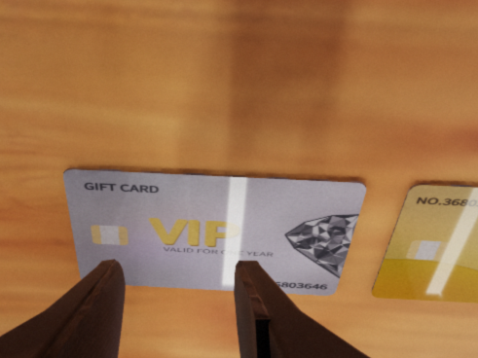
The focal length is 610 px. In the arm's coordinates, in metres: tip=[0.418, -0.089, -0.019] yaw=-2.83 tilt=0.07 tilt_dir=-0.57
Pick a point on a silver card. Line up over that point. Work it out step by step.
Silver card: pixel (274, 224)
Where the gripper would land: (185, 152)
Offset right in the image: about 0.025 m
Offset up in the image: about -0.026 m
Image right, in the arm's axes = (cos(yaw), sin(yaw)) = (cos(-2.83), sin(-2.83)) = (-0.952, -0.307)
Image up, in the arm's axes = (-sin(yaw), cos(yaw)) = (0.307, -0.952)
Move = offset right * image right + offset up * image up = 0.025 * (-0.952, -0.307) + (-0.026) * (0.307, -0.952) = (-0.032, 0.017) m
Target = tip + move = (0.418, -0.089) + (-0.032, 0.017) = (0.386, -0.072) m
Distance to move = sqrt((-0.032)^2 + 0.017^2) = 0.036 m
Lined up already (within 0.02 m)? 0.036 >= 0.02, so no
